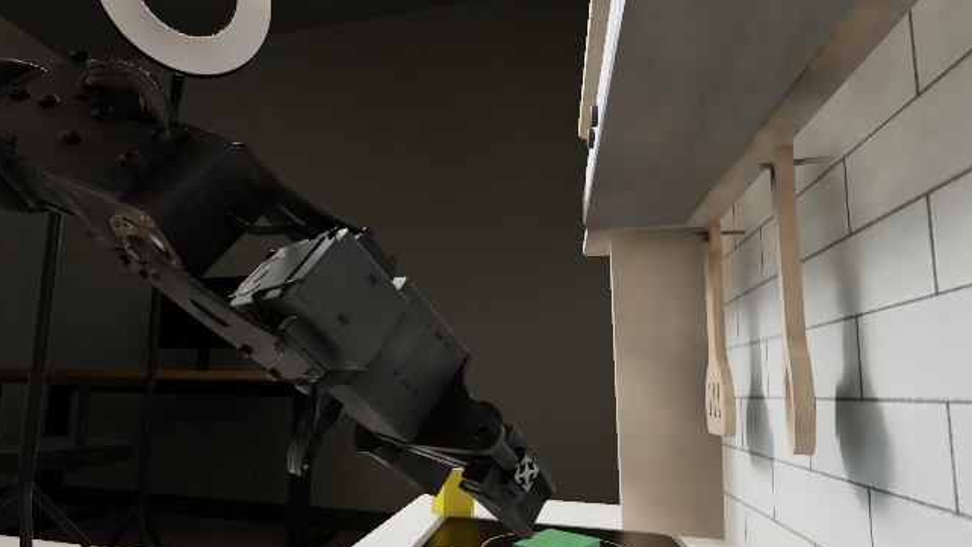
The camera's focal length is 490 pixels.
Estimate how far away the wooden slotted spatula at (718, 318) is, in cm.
34.0
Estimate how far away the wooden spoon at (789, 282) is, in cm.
23.3
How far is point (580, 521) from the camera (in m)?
0.439
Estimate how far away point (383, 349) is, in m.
0.174
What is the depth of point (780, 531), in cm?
29.6
